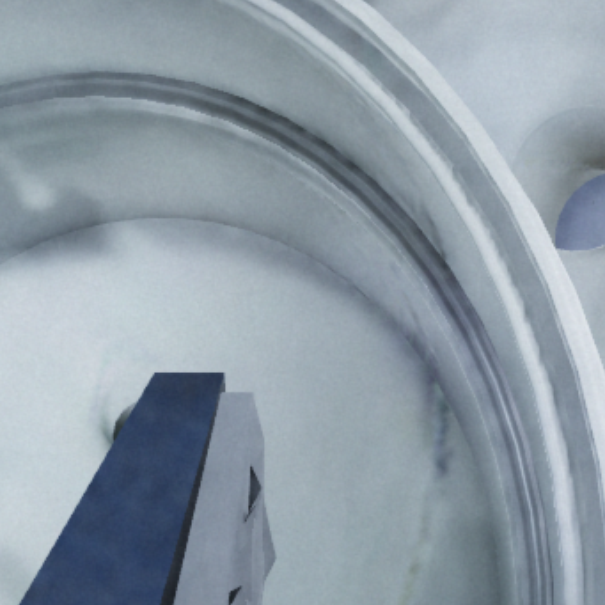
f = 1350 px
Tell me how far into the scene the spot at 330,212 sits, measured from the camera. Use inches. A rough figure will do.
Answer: 5 inches
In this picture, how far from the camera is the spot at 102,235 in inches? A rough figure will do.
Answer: 6 inches
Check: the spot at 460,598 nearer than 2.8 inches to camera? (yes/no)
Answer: no
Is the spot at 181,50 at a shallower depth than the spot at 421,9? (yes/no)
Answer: yes
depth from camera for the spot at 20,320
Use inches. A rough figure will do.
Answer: 6 inches
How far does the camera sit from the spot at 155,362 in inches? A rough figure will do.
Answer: 5 inches
